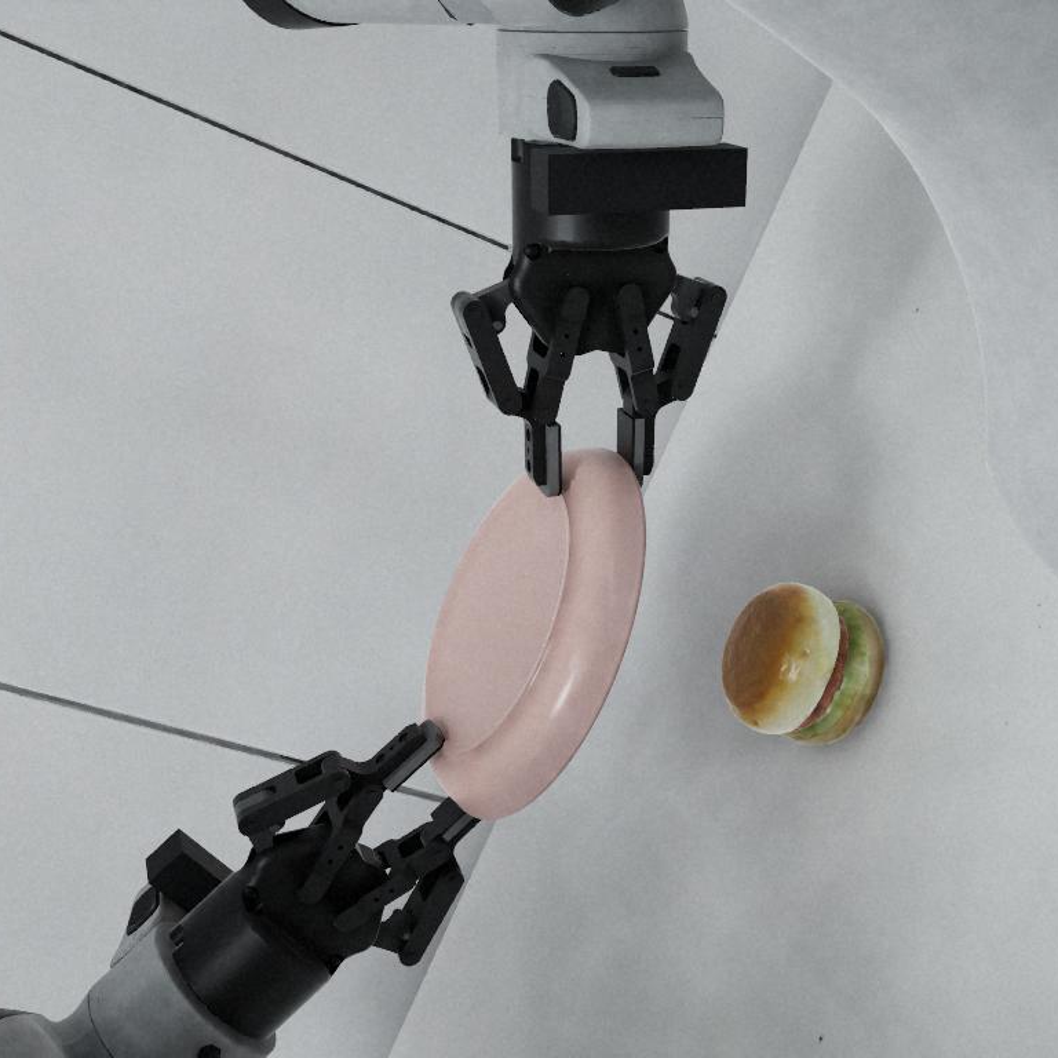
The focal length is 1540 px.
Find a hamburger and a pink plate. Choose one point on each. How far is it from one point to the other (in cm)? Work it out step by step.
Hamburger: at (788, 677), depth ≈ 81.1 cm
Pink plate: at (529, 582), depth ≈ 76.3 cm
Offset in the image plane ≈ 14.4 cm
Depth offset = 81.1 − 76.3 = 4.8 cm
Total distance = √(offset in the image plane² + depth offset²) = √(14.4² + 4.8²) = 15.2 cm
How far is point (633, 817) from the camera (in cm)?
101.8
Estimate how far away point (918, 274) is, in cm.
92.5
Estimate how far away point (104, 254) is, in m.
0.976
